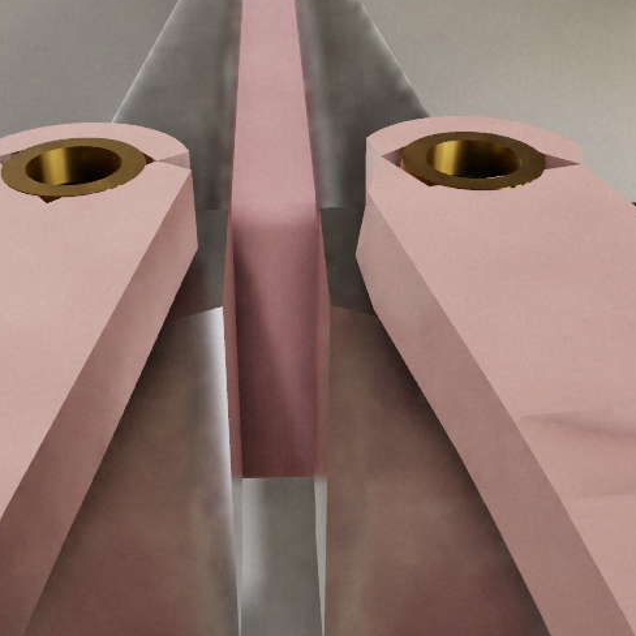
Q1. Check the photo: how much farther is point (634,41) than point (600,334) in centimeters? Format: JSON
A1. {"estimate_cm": 11.4}

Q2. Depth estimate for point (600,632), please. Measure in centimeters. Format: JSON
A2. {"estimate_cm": 2.3}

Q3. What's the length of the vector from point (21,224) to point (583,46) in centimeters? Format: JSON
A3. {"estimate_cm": 12.4}

